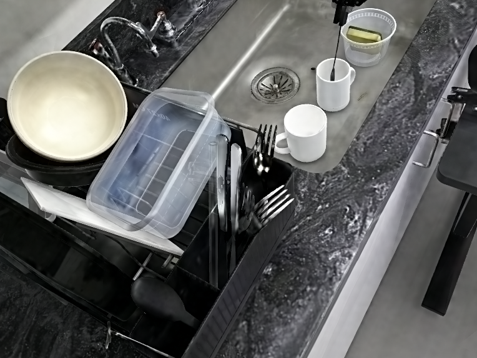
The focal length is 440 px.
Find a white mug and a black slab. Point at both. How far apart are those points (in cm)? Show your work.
White mug: at (334, 97), depth ≈ 89.5 cm
Black slab: at (43, 240), depth ≈ 41.9 cm
Gap across the image ≈ 43.5 cm
Depth gap = 89.5 - 41.9 = 47.6 cm
Distance = sqrt(gap across the image^2 + depth gap^2) = sqrt(43.5^2 + 47.6^2) = 64.5 cm
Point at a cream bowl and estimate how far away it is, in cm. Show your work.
Location: (76, 95)
Opposite edges: (67, 50), (67, 161)
Span in pixels = 161 - 50 = 111 px
Real span ≈ 15.2 cm
Distance from the camera = focal length * real span / span in pixels = 440 * 15.2 / 111 = 60.3 cm
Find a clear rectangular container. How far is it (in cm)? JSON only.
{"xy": [138, 190], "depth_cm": 59.5}
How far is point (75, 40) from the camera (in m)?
0.820
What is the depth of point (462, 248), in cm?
135.9
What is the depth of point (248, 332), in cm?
57.3
